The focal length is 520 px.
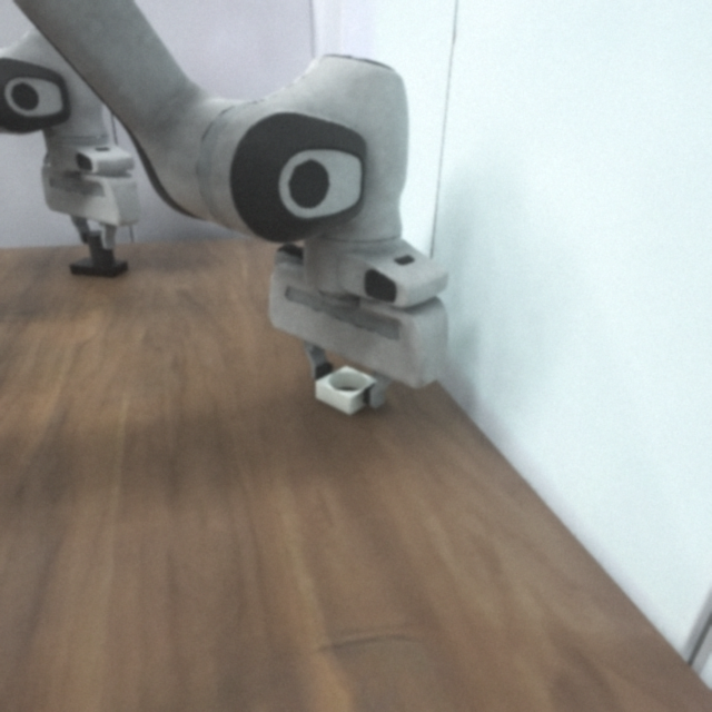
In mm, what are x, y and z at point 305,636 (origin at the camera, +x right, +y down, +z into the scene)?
(-30, 164, 307)

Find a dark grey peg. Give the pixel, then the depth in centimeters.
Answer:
(97, 267), 85.7 centimeters

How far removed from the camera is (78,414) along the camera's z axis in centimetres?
50.5

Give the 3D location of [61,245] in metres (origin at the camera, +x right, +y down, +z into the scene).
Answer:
(-0.577, -0.217, 1.029)

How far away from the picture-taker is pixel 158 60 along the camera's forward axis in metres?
0.380

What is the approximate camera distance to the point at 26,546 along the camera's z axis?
36.0cm

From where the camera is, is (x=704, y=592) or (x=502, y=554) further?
(x=502, y=554)

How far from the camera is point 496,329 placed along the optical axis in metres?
0.480

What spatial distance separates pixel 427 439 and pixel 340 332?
0.129m

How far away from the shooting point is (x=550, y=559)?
365 mm

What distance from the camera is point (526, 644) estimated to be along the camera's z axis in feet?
1.008

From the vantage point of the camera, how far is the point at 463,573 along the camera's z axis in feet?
1.154

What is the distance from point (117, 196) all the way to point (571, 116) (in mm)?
640

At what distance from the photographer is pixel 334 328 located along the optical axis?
499 mm

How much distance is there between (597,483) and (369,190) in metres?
0.275

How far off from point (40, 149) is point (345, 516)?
36.88 inches

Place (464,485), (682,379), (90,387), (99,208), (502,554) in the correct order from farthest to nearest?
(99,208)
(90,387)
(464,485)
(502,554)
(682,379)

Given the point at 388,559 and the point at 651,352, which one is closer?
the point at 651,352
